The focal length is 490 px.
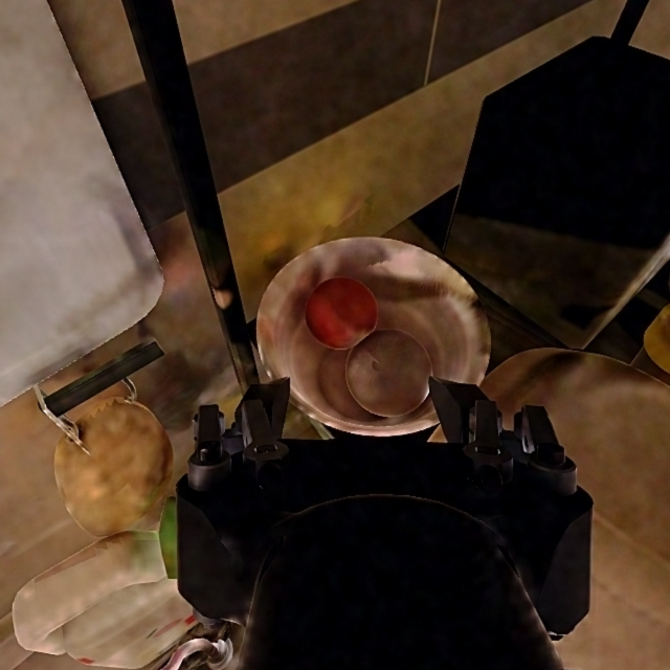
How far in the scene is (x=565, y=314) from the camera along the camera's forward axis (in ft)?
1.148

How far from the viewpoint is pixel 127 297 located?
11.71 inches

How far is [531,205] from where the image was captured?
0.313m

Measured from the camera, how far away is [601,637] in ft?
0.722

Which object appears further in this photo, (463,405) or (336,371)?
(336,371)

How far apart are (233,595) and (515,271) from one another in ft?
1.028

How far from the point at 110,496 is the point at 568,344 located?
342mm

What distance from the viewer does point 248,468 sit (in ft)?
0.390

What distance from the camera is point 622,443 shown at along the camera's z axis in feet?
0.799

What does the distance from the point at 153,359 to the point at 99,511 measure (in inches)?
5.90

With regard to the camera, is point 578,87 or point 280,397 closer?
point 280,397

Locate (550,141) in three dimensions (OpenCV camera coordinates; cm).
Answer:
(12.4, -11.4, 27.5)

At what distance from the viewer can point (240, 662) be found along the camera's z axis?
3.03 inches

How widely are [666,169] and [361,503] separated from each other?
0.265 metres

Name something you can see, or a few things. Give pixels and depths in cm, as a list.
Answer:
- onion [392,384]: 30.1 cm
- white plastic container [54,611]: 35.5 cm
- tomato [343,315]: 30.7 cm
- black box [556,156]: 27.8 cm

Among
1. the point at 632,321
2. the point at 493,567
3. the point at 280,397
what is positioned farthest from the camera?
the point at 632,321

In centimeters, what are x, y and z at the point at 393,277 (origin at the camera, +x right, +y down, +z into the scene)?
(4.0, -4.3, 34.1)

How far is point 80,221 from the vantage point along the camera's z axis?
0.785ft
